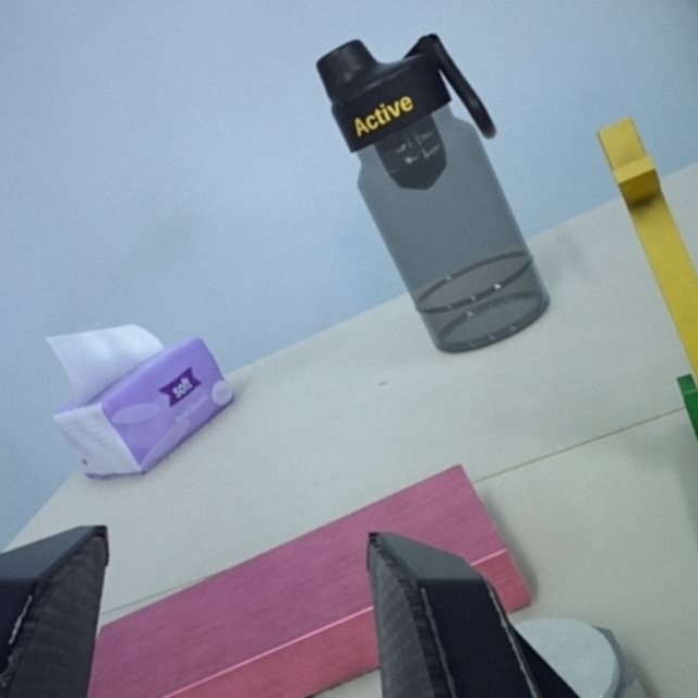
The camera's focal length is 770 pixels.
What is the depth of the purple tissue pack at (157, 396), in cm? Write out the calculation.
Real span ≈ 14.6 cm
Edges: (54, 412), (228, 385)
Apparent span = √((228 - 54)² + (412 - 385)²) = 176 px
Depth = focal length × real span / apparent span = 770 × 14.6 / 176 = 63.9 cm
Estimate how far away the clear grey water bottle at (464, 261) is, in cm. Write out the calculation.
Real span ≈ 14.2 cm
Edges: (402, 128), (502, 340)
Apparent span = √((502 - 402)² + (340 - 128)²) = 234 px
Depth = focal length × real span / apparent span = 770 × 14.2 / 234 = 46.7 cm
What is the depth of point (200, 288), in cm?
101.1
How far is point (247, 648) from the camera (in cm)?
26.3
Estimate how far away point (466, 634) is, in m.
0.067
